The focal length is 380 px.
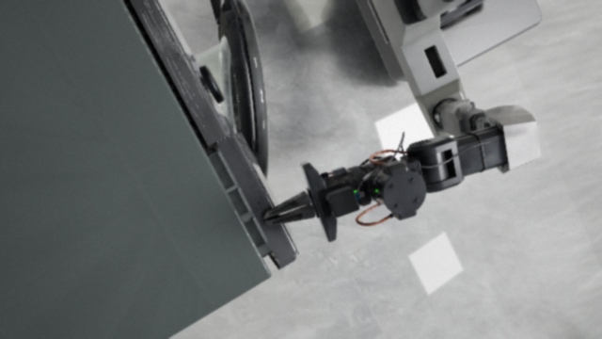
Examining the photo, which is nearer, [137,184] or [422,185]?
[422,185]

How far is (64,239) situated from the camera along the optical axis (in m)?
0.50

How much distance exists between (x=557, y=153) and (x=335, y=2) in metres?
1.23

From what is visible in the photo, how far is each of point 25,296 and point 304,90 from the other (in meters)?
1.12

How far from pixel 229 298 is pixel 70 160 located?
28.8cm

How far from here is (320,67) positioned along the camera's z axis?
1.46 m

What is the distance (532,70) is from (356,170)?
157.2 cm

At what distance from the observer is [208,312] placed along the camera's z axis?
0.55 meters

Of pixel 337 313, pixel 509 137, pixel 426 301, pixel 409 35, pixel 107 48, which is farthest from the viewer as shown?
pixel 426 301

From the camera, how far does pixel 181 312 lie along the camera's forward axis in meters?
0.54

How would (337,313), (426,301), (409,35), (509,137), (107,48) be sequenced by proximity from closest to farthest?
(107,48)
(509,137)
(409,35)
(337,313)
(426,301)

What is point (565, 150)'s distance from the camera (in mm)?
1764

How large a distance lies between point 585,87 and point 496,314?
3.739ft

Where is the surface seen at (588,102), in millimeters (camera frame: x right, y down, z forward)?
(1356, -317, 1790)

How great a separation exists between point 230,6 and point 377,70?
0.81 metres

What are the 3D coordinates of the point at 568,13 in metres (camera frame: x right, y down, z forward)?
(1.234, -0.718, 1.749)

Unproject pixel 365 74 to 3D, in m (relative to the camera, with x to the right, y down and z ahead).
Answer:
(0.256, -0.376, 1.508)

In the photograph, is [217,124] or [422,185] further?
[217,124]

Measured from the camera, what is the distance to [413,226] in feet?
5.17

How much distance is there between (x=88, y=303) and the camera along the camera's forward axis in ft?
1.67

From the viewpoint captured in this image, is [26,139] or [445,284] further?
[445,284]

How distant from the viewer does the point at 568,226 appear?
178.0 cm

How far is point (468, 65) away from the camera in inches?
63.94
